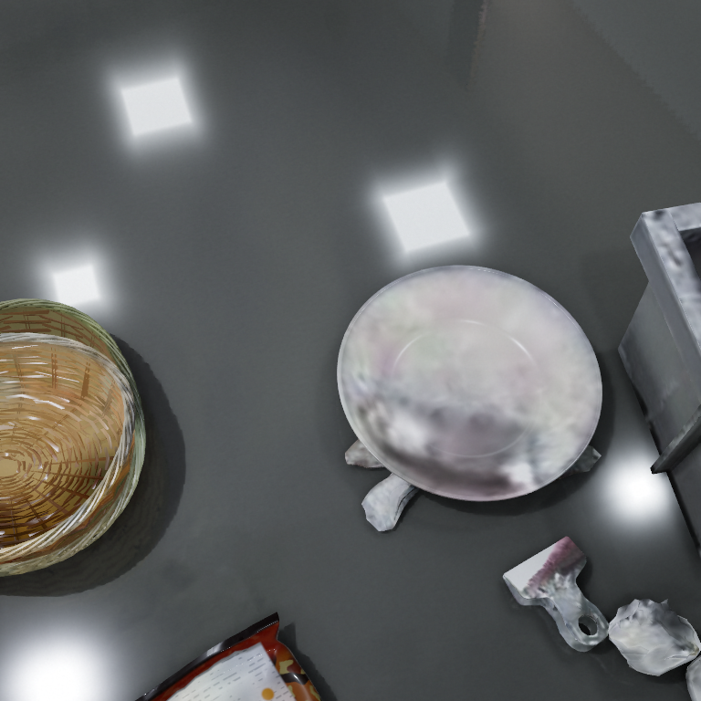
Comparing how far the crumpled paper near (646,630) and the white plate near (463,391) are from the camera, the nearer is the crumpled paper.
The segment joining the white plate near (463,391) and the surface at (491,405) has a length of 3 cm.
The z-distance from the camera to the surface at (491,405) is 71 cm.
